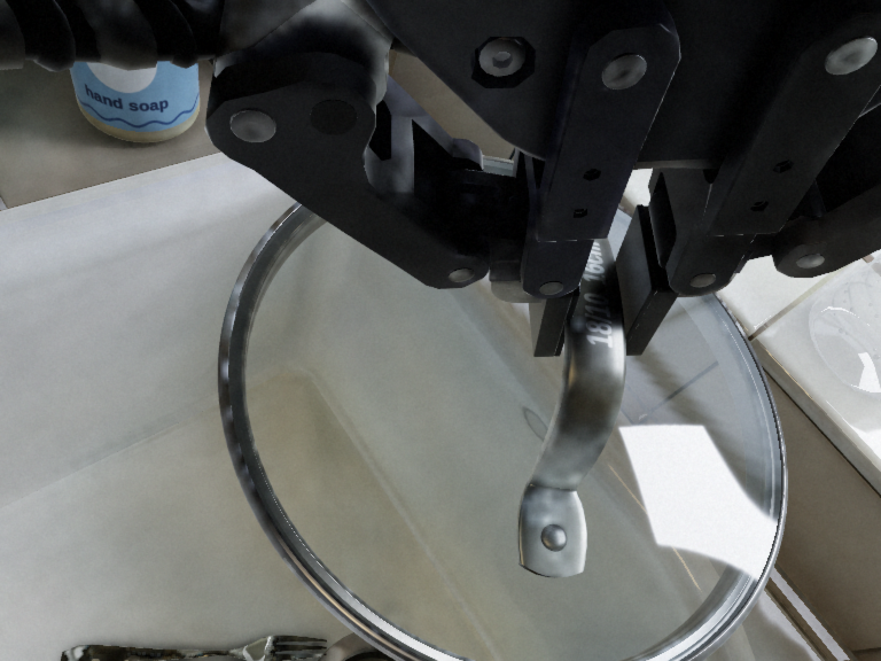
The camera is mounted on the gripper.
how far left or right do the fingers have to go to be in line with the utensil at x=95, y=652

Should be 289mm left.

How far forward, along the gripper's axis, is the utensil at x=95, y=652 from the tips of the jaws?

Something like 322mm.

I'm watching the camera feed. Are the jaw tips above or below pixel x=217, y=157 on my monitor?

The jaw tips appear below pixel x=217, y=157 in the frame.

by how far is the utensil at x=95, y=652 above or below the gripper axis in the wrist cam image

94mm down relative to the gripper axis.

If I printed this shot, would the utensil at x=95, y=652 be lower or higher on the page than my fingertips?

In the shot, the utensil at x=95, y=652 appears lower than the fingertips.

